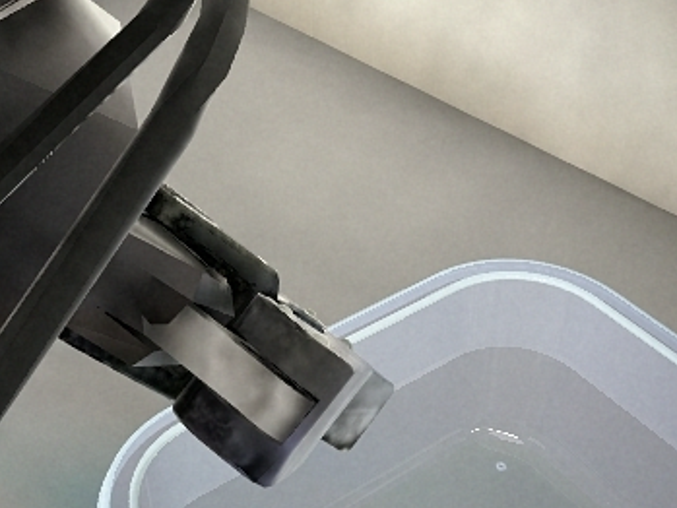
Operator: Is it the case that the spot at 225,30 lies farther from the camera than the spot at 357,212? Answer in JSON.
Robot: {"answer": false}
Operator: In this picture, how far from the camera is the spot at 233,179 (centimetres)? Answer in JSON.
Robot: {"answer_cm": 53.3}
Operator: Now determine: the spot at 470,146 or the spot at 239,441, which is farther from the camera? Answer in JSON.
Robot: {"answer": "spot at 470,146"}
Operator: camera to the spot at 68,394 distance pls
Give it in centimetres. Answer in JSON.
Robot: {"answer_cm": 42.9}
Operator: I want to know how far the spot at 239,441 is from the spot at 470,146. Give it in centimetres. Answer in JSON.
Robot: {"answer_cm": 35.7}
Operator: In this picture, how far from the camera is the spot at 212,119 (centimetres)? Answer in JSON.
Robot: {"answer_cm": 57.2}
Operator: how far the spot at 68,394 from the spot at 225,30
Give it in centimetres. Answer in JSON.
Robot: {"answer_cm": 30.6}
